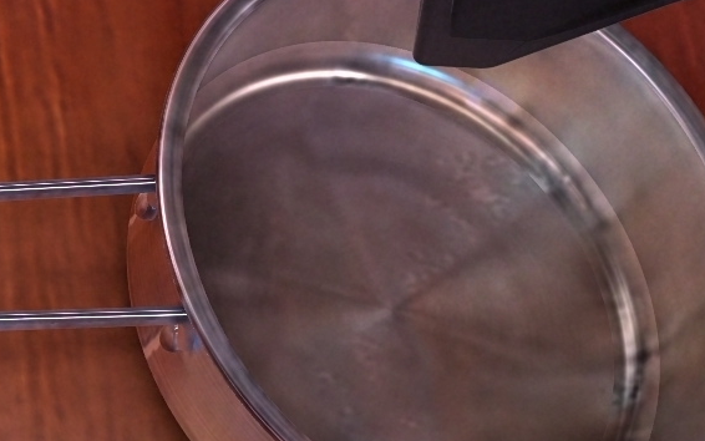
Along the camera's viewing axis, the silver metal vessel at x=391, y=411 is 36.9 centimetres out.
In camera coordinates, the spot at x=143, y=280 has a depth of 34.9 centimetres.
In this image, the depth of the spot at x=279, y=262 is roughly 37.2 centimetres.
